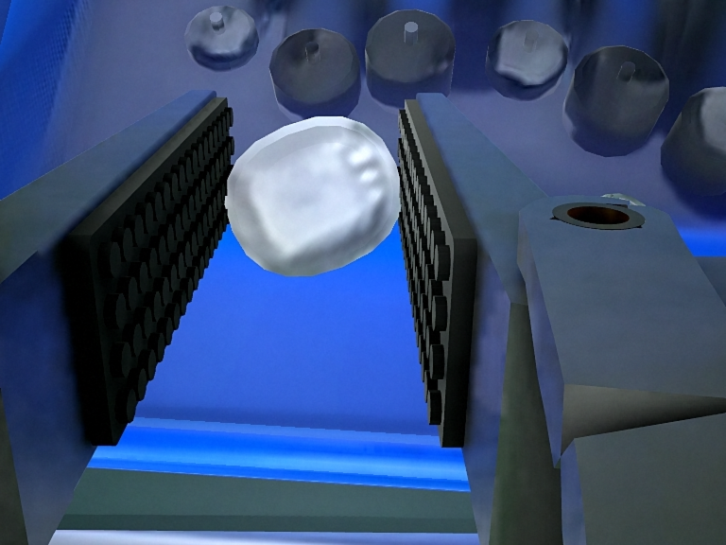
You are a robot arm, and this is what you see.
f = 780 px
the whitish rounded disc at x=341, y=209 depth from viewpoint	13.7 cm
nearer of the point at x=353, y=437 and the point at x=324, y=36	the point at x=353, y=437
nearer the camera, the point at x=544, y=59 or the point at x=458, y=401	the point at x=458, y=401
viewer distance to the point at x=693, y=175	22.9 cm
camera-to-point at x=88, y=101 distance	24.8 cm
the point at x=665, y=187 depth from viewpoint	23.8 cm
